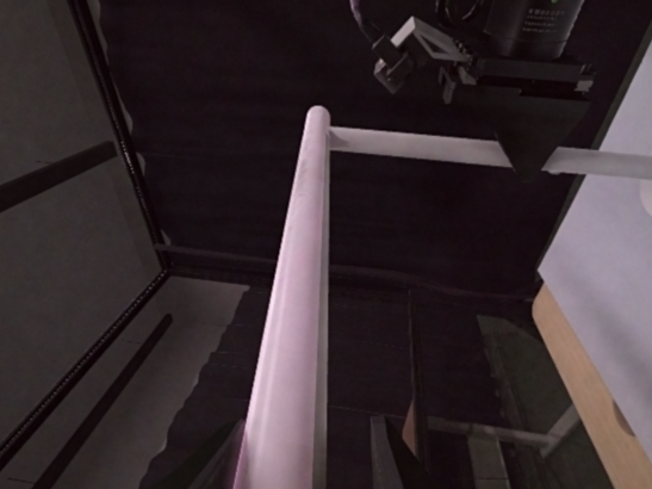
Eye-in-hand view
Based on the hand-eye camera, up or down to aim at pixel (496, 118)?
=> up
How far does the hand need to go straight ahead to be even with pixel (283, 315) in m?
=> 0.017
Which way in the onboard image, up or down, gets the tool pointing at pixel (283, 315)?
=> up
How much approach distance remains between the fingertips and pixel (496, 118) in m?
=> 0.142
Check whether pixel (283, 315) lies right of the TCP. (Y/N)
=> N
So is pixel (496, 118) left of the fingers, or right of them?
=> right
